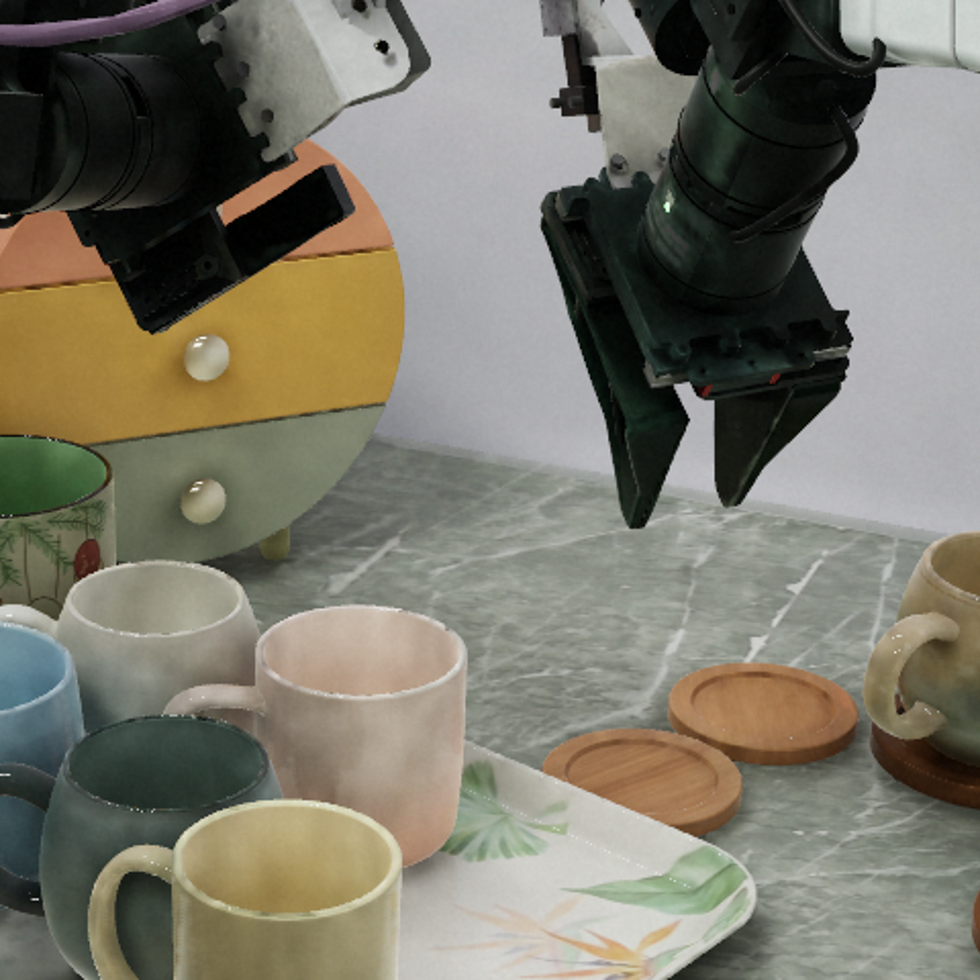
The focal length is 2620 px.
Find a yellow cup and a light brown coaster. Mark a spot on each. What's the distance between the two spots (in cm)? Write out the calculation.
Yellow cup: pixel (229, 901), depth ≈ 96.1 cm
Light brown coaster: pixel (729, 719), depth ≈ 124.1 cm
Difference across the image ≈ 21.2 cm
Depth difference = 124.1 - 96.1 = 28.0 cm
Straight-line distance = √(difference across the image² + depth difference²) = √(21.2² + 28.0²) = 35.1 cm
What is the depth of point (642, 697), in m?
1.274
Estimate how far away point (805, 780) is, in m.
1.202
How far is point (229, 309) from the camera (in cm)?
131.5
